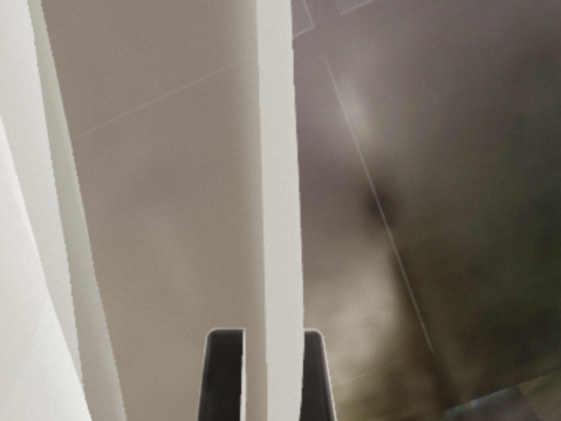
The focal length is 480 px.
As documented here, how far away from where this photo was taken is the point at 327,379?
0.084 meters

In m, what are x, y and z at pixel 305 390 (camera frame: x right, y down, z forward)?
(0.004, 0.031, 0.082)

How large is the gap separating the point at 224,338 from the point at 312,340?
0.017 m

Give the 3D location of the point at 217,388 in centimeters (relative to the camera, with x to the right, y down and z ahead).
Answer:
(-1.1, 3.1, 8.2)

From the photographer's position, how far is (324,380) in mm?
84

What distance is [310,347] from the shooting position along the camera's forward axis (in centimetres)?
9.0

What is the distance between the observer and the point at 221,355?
87 mm

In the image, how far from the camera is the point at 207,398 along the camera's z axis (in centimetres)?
8.0

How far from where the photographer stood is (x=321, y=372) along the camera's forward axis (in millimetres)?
85

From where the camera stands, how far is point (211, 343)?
9.0cm

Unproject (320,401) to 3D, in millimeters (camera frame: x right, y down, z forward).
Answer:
(6, 32, 80)

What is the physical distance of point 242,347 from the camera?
3.51 inches

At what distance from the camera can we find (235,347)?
89 millimetres
